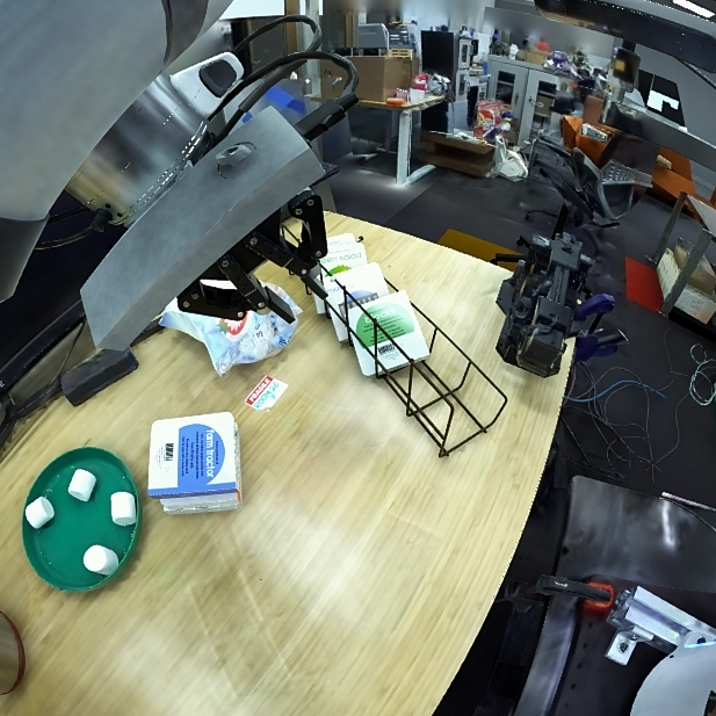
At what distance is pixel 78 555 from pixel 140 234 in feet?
1.294

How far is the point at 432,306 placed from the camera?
591mm

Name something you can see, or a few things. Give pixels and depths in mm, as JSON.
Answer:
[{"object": "tractor booklet", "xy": [182, 470], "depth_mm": 357}, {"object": "black block", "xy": [80, 387], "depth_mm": 442}, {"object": "white cylinder", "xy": [125, 505], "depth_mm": 338}, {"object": "dark wire basket", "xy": [375, 322], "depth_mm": 406}]

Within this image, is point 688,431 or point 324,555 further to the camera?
point 688,431

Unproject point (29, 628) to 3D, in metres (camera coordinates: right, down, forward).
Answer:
(-0.383, 0.314, 0.240)

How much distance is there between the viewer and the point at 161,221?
14.5 cm

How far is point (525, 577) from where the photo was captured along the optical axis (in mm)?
941

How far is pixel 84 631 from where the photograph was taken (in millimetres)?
257

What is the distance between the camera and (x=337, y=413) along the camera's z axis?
0.459m

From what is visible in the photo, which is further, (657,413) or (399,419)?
(657,413)

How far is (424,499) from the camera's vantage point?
1.266 ft

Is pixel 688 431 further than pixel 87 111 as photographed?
Yes

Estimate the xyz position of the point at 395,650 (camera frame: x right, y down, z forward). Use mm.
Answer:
(34, 273, 280)

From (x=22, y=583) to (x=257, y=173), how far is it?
0.527 meters

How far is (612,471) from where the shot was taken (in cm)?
115.5

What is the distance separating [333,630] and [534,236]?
1.946 feet

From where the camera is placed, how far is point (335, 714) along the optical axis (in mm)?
236

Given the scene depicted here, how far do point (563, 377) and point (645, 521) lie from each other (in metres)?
0.249
